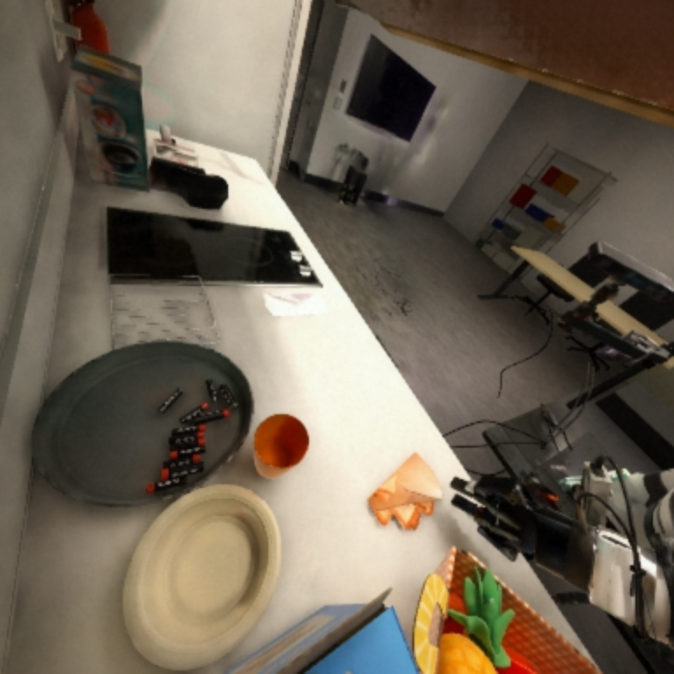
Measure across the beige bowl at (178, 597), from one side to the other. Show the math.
Physical span ≈ 15.1 cm
Edges: (138, 545), (266, 609)
Span in the image = sqrt((266 - 138)^2 + (609 - 545)^2) = 143 px
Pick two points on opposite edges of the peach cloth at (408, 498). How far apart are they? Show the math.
Physical span ≈ 8.0 cm
Edges: (388, 477), (422, 512)
Span in the image = sqrt((422 - 388)^2 + (512 - 477)^2) = 49 px
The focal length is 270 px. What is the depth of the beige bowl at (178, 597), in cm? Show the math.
Distance = focal length * physical span / span in the image = 270 * 15.1 / 143 = 28.5 cm
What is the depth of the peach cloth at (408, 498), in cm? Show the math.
Distance = focal length * physical span / span in the image = 270 * 8.0 / 49 = 44.1 cm
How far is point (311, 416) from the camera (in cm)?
51.3
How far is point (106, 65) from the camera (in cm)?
69.0
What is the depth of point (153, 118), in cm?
114.5
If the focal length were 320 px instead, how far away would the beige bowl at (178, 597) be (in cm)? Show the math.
Distance = focal length * physical span / span in the image = 320 * 15.1 / 143 = 33.8 cm
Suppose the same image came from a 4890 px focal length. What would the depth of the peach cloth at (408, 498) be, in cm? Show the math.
Distance = focal length * physical span / span in the image = 4890 * 8.0 / 49 = 798.4 cm
